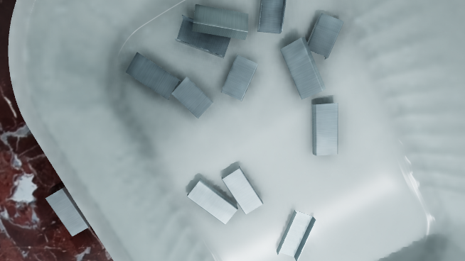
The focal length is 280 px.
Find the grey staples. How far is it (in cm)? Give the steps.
Location: (294, 244)
Edges: (287, 254), (305, 214)
Apparent size = √((305 - 287)² + (254 - 214)²) = 44 px
Physical size ≈ 2.9 cm
Depth = focal length · physical size / apparent size = 280 · 2.9 / 44 = 18.5 cm
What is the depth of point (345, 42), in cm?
15.8
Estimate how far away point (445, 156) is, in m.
0.145
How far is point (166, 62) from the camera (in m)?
0.161
